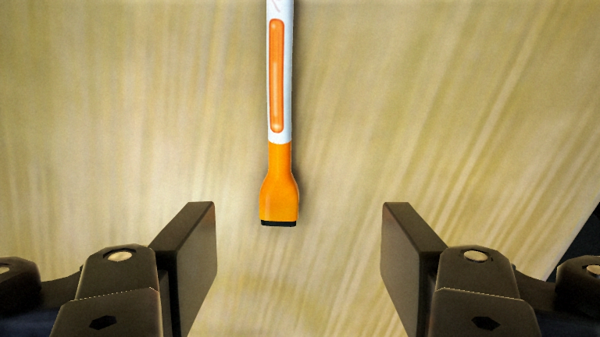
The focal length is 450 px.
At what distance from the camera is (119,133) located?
208mm

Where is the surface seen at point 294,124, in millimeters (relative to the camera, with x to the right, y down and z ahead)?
(-3, -20, 204)

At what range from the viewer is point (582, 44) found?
0.183 meters

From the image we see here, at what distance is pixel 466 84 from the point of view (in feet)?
0.632

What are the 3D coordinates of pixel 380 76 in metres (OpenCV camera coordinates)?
(0.034, -0.039, 0.191)

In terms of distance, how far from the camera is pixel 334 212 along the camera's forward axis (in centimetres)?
22.8

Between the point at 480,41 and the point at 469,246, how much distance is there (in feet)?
0.417

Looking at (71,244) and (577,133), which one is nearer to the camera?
(577,133)

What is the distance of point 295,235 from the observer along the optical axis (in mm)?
236

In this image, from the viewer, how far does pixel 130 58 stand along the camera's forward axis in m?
0.190

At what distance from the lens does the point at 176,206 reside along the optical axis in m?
0.228

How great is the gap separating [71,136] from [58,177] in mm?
26

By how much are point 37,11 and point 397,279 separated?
0.568 feet

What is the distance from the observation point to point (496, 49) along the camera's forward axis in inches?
7.27

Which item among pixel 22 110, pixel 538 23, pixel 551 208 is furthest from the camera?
pixel 551 208

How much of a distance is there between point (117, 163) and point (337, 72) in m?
0.113

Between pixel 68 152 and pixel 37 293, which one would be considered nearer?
pixel 37 293

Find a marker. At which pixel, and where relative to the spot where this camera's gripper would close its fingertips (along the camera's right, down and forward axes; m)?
(280, 133), offset (-0.008, -0.033, 0.067)
